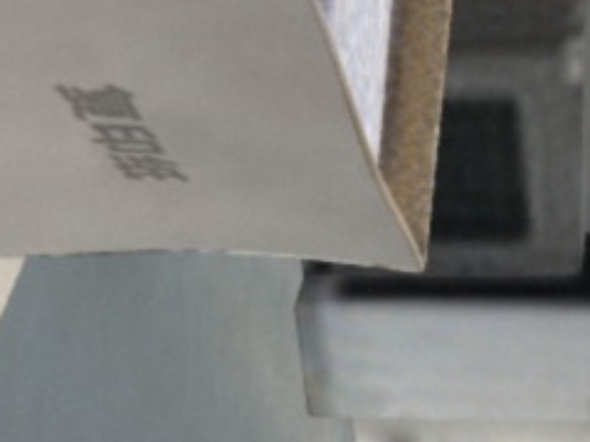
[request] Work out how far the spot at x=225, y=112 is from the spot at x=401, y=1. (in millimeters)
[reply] 187 mm.
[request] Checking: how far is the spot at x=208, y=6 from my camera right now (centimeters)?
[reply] 56.0 cm.
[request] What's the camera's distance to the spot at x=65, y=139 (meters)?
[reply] 0.655 m.
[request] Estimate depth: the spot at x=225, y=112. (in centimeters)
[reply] 61.6 cm.
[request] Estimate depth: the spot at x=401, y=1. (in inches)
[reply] 30.8 in.
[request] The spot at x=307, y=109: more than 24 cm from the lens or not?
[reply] Yep.
